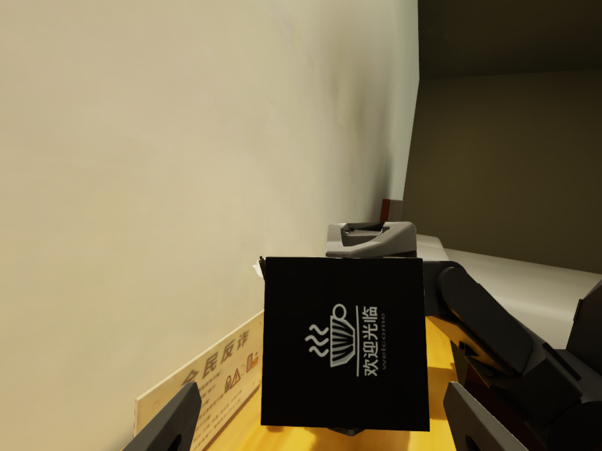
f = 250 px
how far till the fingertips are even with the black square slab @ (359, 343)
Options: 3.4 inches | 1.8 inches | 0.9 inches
0.9 inches
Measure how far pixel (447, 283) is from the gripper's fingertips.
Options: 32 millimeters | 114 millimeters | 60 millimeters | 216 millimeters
216 millimeters
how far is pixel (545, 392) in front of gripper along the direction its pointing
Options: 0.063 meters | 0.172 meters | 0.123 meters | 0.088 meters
0.123 meters
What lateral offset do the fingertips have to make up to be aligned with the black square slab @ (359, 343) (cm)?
right 1.8 centimeters
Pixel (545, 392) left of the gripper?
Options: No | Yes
No
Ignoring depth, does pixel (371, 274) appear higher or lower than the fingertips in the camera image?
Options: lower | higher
higher
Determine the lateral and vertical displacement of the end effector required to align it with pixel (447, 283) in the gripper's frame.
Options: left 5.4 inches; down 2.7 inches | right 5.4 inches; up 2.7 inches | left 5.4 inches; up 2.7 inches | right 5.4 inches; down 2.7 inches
right 5.4 inches; down 2.7 inches
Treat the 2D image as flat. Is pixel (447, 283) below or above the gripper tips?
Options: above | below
above
